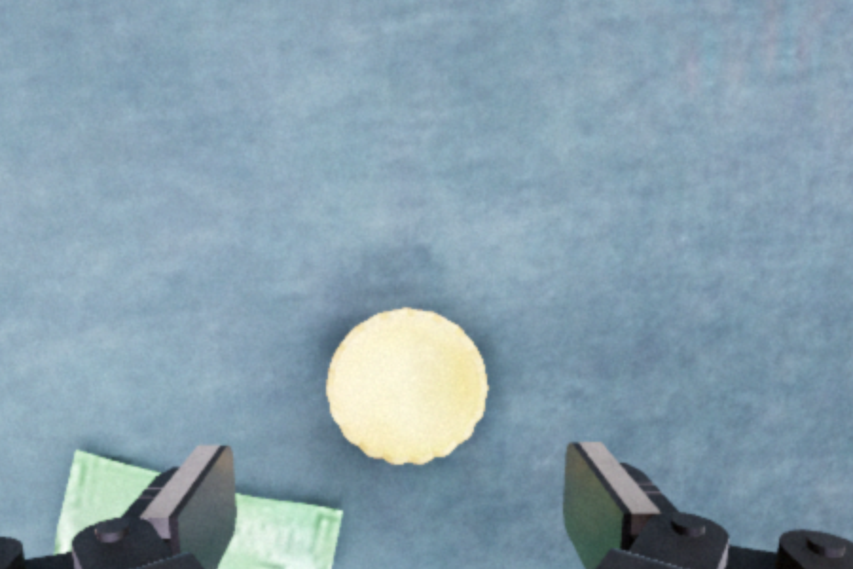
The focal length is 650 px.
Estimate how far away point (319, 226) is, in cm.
20.2
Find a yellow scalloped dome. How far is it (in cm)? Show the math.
Pixel: (436, 380)
Edges: (327, 386), (486, 386)
Size in the image = 486 - 327 = 159 px
Physical size ≈ 4.7 cm
Distance = focal length * physical size / size in the image = 650 * 4.7 / 159 = 19.2 cm
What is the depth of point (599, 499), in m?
0.125
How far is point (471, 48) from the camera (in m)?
0.191
